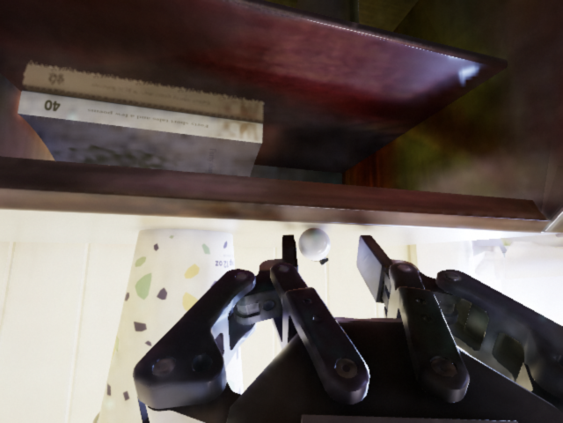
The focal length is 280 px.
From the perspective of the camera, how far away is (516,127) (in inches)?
7.50

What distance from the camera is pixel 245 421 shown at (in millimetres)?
64

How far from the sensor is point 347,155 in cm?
36.6

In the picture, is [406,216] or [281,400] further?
[406,216]

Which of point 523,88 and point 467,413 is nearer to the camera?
point 467,413

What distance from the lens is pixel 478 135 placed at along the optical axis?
8.57 inches

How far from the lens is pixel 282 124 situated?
0.286 m

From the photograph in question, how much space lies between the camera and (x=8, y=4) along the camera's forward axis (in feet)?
0.506

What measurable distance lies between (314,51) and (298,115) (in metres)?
0.084

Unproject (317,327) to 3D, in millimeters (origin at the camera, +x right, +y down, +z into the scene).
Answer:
(11, 35, 84)

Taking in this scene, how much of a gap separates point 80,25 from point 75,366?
0.370 metres

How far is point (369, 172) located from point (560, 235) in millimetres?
595

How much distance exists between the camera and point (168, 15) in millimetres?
160

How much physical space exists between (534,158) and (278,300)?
0.187 m

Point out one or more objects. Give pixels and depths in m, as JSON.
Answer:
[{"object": "white marker", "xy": [313, 241], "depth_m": 0.140}]

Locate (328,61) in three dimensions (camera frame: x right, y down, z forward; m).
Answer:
(0.033, -0.104, 0.194)

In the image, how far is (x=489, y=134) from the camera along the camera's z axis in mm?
209

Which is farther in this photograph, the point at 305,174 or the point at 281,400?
the point at 305,174
